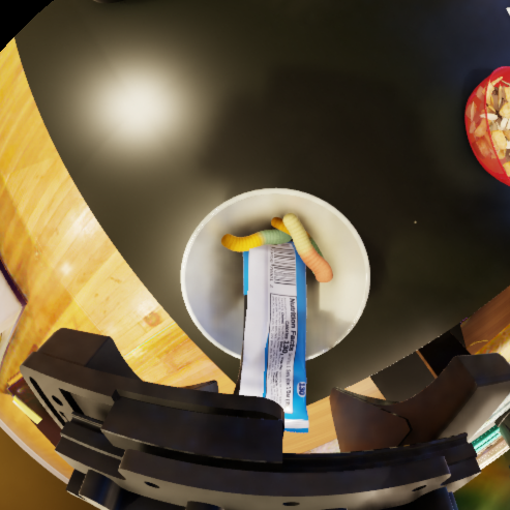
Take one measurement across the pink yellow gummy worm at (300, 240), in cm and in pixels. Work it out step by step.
Real size ≈ 5.5 cm
Endpoints: (284, 216), (328, 281)
Apparent size = √((328 − 284)² + (281 − 216)²) = 78 px
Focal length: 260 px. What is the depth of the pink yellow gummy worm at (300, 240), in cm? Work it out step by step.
Distance from the camera = focal length × real size / apparent size = 260 × 5.5 / 78 = 18.3 cm
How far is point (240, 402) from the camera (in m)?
0.04
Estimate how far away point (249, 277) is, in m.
0.16
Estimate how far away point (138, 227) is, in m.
0.19
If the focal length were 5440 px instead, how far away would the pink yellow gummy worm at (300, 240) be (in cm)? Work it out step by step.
Distance from the camera = focal length × real size / apparent size = 5440 × 5.5 / 78 = 383.6 cm
